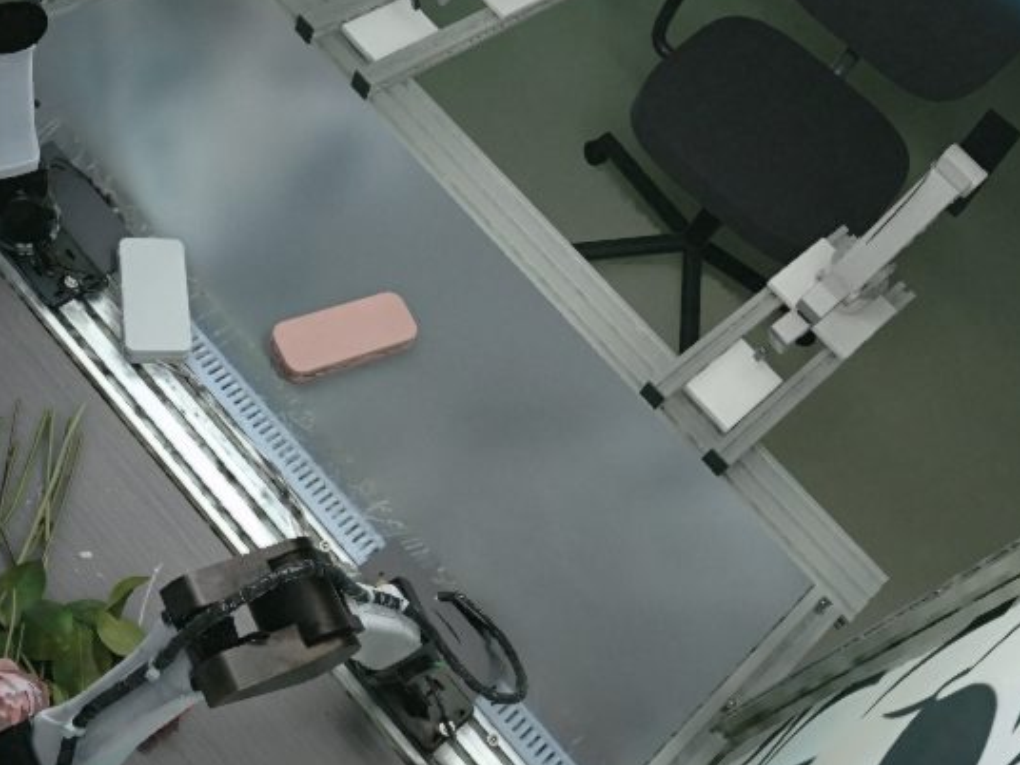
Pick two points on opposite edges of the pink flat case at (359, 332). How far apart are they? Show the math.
True size ~ 16.8 cm
Endpoints: (274, 357), (411, 317)
Size in pixels = sqrt((411 - 274)**2 + (357 - 317)**2) = 143 px
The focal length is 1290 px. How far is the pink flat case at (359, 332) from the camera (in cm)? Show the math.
Distance from the camera = focal length * true size / size in pixels = 1290 * 16.8 / 143 = 151.6 cm
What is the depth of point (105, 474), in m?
1.32
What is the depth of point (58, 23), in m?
1.59
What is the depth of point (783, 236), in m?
2.21
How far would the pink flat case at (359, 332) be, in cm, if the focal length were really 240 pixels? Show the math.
Distance from the camera = focal length * true size / size in pixels = 240 * 16.8 / 143 = 28.2 cm
